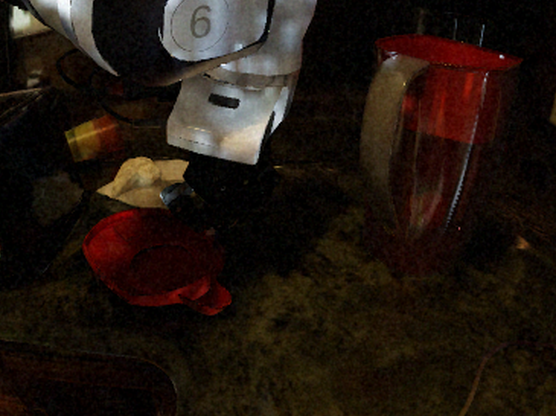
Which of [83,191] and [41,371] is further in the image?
[83,191]

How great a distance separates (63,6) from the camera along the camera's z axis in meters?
0.164

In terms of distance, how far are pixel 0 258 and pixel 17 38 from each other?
653 millimetres

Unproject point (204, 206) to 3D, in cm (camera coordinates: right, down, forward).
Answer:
(-7.6, -0.2, 39.8)

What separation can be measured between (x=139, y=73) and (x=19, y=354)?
15.43 inches

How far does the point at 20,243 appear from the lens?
360 millimetres

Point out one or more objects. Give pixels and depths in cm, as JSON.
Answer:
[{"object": "toaster", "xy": [9, 209], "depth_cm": 34.5}, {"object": "red plastic pitcher lid", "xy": [153, 227], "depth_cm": 47.6}]

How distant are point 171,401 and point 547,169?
29.83 inches

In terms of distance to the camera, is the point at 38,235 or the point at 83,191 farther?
the point at 83,191

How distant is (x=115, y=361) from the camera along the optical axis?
381mm

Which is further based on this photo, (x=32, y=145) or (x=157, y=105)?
(x=157, y=105)

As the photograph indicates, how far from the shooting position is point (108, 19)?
0.151m

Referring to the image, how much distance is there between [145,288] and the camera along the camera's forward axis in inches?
14.79

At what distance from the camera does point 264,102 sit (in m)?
0.257

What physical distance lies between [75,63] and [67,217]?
0.490 metres

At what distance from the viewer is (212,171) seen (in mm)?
322

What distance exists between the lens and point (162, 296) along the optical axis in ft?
1.152

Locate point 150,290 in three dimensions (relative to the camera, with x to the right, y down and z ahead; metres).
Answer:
(-0.130, 0.084, 0.375)
